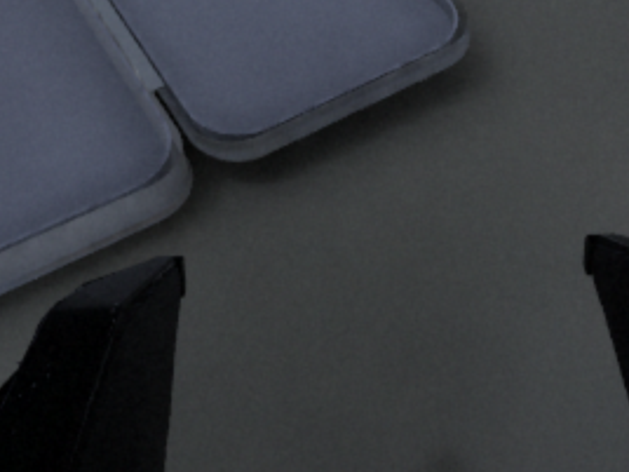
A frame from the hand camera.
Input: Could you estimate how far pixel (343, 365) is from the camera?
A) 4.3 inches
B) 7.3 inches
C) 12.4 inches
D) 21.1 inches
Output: B)
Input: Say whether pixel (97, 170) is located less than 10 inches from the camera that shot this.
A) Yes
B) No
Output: A)
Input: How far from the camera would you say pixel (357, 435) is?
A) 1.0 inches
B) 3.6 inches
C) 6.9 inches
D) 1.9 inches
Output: C)
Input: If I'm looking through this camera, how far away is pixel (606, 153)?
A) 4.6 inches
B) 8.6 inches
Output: B)
